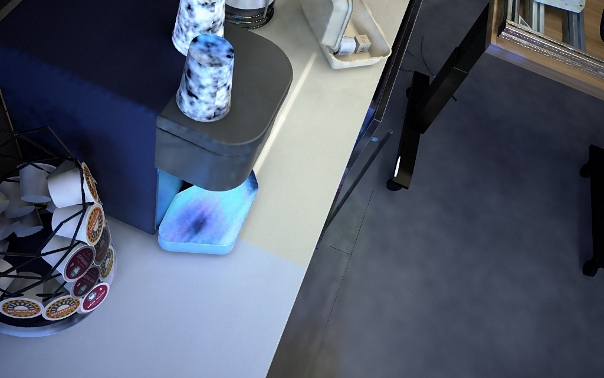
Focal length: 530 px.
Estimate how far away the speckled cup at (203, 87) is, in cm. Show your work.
Actual size ≈ 10.0 cm
Endpoints: (202, 121), (207, 33)
Apparent size = √((207 − 202)² + (121 − 33)²) = 88 px
Depth = focal length × actual size ÷ apparent size = 530 × 10.0 ÷ 88 = 60.2 cm
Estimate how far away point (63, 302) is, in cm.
69.8
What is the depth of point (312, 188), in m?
1.004
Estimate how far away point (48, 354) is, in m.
0.751
